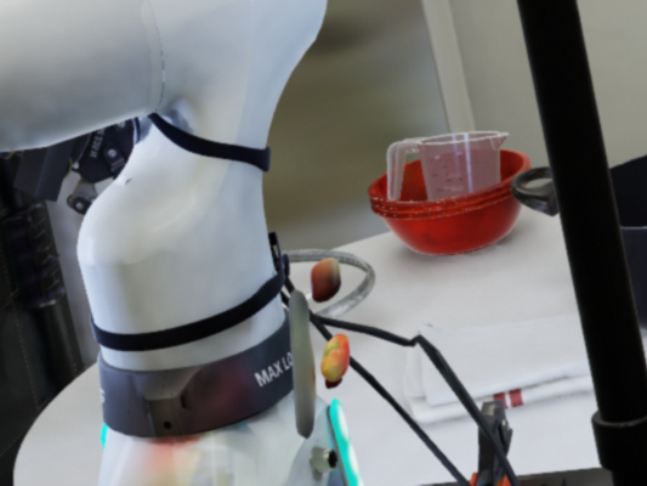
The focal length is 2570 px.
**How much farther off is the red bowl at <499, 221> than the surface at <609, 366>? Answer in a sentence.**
Relative to the camera, the red bowl at <499, 221> is deeper than the surface at <609, 366> by 1.25 m.

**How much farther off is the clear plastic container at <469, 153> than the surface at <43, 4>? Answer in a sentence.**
Relative to the camera, the clear plastic container at <469, 153> is deeper than the surface at <43, 4> by 1.10 m.

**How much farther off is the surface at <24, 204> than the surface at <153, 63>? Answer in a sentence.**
Relative to the camera, the surface at <24, 204> is deeper than the surface at <153, 63> by 1.32 m.

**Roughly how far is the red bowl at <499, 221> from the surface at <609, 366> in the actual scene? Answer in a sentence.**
The estimated distance from the surface at <609, 366> to the red bowl at <499, 221> is 1.25 m.

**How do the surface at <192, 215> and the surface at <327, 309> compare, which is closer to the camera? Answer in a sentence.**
Looking at the surface at <192, 215> and the surface at <327, 309>, the camera sits closer to the surface at <192, 215>.

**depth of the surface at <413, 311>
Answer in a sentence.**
The camera sees the surface at <413, 311> at a depth of 2.39 m.

